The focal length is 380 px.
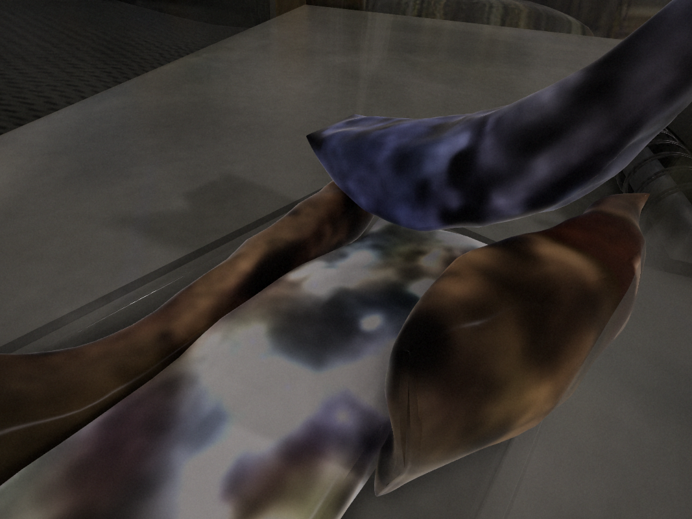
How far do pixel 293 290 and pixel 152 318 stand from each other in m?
0.026

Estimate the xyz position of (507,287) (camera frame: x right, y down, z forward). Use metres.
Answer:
(0.017, 0.003, 0.040)

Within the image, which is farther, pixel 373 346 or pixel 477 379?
pixel 373 346

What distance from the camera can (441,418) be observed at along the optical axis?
0.038m

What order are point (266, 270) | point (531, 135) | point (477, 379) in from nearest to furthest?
point (477, 379) → point (531, 135) → point (266, 270)

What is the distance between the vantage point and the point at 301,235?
0.298 feet

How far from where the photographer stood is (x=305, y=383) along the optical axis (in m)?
0.058

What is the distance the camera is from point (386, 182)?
8.4 centimetres

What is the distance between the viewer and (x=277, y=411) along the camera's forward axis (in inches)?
2.14

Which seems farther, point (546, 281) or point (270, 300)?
point (270, 300)

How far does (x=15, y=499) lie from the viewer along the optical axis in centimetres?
4.6

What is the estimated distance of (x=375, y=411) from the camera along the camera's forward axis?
56mm

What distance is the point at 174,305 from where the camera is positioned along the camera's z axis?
0.243 ft

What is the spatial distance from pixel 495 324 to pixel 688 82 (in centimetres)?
4.2

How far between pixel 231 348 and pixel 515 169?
2.21 inches

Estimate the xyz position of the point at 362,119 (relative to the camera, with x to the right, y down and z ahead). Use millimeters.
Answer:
(5, -39, 106)

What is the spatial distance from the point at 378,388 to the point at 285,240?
0.043 m
